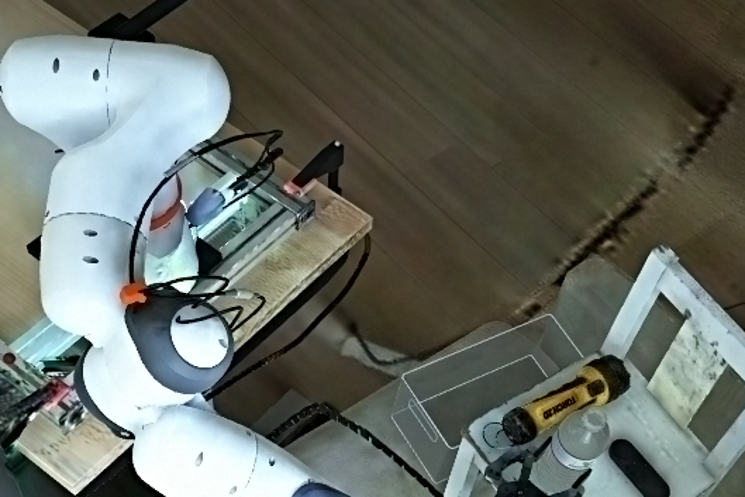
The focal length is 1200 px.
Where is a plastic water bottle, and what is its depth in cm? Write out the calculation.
Location: (572, 444)
Opposite edges: (552, 440), (590, 467)
Apparent size = sqrt((590 - 552)^2 + (467 - 440)^2) = 47 px
Actual size ≈ 6.1 cm
Depth = focal length * actual size / apparent size = 1200 * 6.1 / 47 = 155.7 cm
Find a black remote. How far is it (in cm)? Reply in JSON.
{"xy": [642, 468], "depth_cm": 171.2}
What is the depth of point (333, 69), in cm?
304.5
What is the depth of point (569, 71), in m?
3.142
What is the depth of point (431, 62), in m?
3.100
